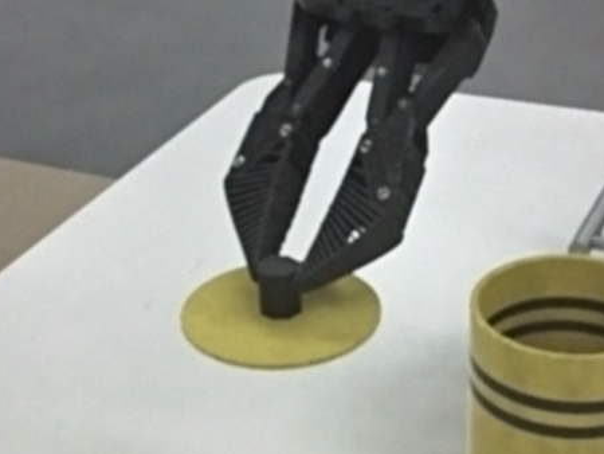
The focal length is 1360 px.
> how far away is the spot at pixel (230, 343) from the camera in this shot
57.2 cm
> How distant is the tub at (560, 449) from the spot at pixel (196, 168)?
45.2 cm
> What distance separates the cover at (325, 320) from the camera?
58.5 cm
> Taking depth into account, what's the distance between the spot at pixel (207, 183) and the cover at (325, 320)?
34.4 cm
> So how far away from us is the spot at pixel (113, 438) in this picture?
66.3 cm
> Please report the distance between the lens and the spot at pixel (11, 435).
66.9 cm
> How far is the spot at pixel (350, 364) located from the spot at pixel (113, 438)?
13.0 cm
